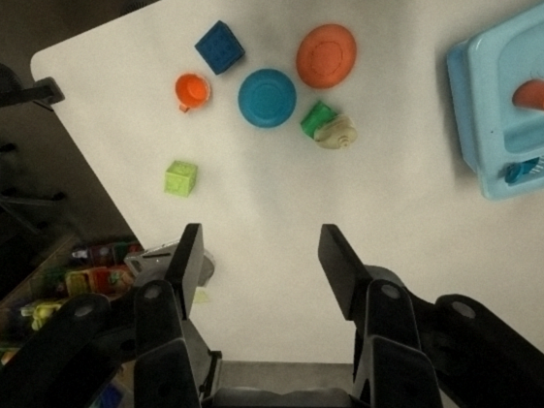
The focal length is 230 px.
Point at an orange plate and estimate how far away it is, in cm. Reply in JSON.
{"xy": [328, 60], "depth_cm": 37.7}
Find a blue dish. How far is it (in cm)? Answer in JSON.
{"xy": [270, 94], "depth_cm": 38.0}
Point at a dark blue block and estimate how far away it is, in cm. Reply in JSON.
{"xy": [222, 42], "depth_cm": 34.6}
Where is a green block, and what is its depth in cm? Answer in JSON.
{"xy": [327, 113], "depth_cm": 37.7}
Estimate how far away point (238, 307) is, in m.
0.77
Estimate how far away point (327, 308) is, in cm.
71.1
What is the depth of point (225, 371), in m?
0.94
